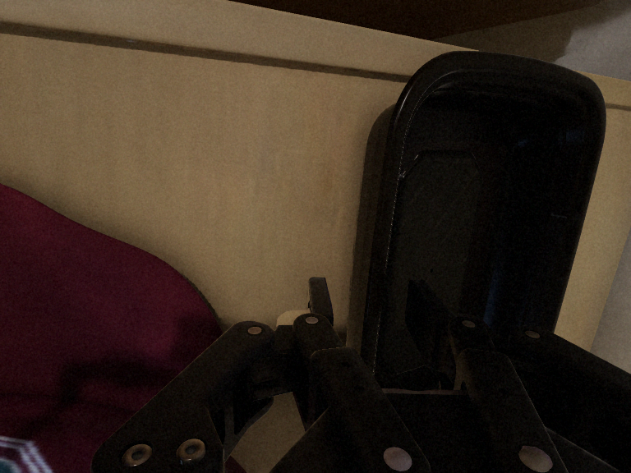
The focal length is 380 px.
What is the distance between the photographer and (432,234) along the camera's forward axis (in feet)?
0.71

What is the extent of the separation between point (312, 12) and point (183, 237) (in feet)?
1.26

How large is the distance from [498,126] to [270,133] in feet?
0.47

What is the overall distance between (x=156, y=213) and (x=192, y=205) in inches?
0.55

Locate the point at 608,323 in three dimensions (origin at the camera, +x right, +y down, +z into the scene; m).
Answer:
(0.284, 0.084, 0.365)

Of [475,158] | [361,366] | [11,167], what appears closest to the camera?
[361,366]

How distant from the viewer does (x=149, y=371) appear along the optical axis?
14.8cm

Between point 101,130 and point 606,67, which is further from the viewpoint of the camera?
point 606,67

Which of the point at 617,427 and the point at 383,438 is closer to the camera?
the point at 383,438

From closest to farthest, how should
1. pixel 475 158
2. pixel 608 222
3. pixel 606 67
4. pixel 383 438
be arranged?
pixel 383 438, pixel 475 158, pixel 608 222, pixel 606 67

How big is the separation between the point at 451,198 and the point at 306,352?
5.86 inches

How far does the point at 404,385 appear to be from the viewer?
249 millimetres

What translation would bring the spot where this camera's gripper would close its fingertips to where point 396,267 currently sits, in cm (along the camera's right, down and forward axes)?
(2.3, -1.0, 4.2)

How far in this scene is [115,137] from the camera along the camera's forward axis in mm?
133

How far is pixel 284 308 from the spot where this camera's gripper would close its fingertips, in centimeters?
4.3

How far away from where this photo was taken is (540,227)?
0.23 meters

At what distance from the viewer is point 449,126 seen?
0.20 m

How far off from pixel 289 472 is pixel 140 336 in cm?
9.3

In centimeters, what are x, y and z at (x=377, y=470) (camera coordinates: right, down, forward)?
(1.0, 4.0, 6.4)

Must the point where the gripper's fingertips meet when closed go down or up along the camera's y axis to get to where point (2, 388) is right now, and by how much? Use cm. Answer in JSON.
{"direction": "down", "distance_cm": 2.7}

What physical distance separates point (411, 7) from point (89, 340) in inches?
16.12

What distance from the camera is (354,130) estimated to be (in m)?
0.18

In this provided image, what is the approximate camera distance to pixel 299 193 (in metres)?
0.17

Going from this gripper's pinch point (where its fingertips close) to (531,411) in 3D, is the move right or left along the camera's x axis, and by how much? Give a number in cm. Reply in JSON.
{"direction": "right", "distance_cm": 2.3}

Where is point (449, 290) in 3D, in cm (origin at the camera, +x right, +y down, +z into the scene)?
(8.5, 3.4, 23.9)

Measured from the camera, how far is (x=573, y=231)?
0.22 metres

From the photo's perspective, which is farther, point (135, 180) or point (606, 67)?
point (606, 67)
